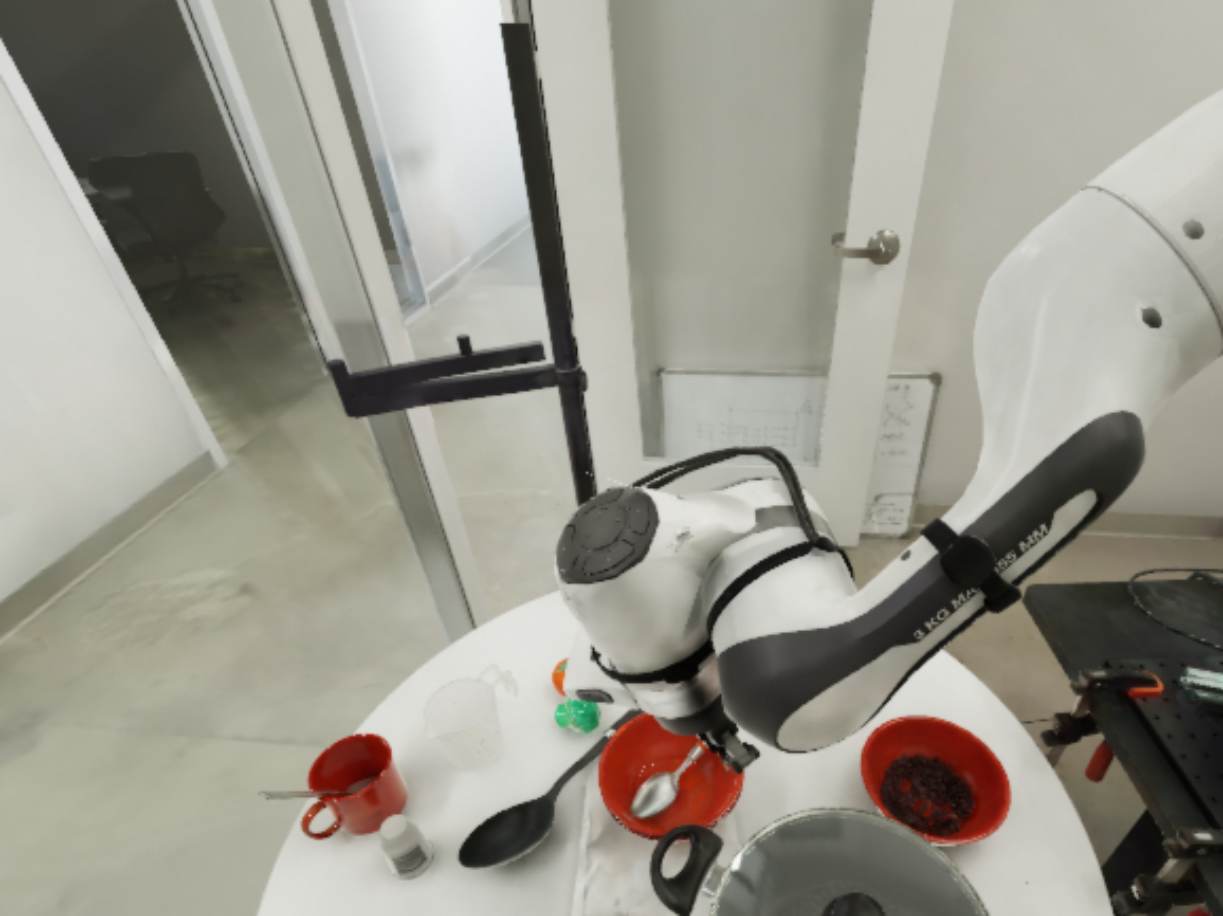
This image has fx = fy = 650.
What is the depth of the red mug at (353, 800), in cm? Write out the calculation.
Actual span ≈ 10.8 cm
Edges: (347, 738), (357, 835)
Span in pixels = √((357 - 347)² + (835 - 738)²) = 98 px
Depth = focal length × actual span / span in pixels = 650 × 10.8 / 98 = 71.6 cm
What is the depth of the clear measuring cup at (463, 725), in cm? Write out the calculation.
Actual span ≈ 10.9 cm
Edges: (452, 763), (479, 675)
Span in pixels = √((479 - 452)² + (763 - 675)²) = 92 px
Depth = focal length × actual span / span in pixels = 650 × 10.9 / 92 = 77.0 cm
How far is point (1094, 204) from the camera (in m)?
0.309
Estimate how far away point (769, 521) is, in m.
0.400
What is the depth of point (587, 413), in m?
2.062
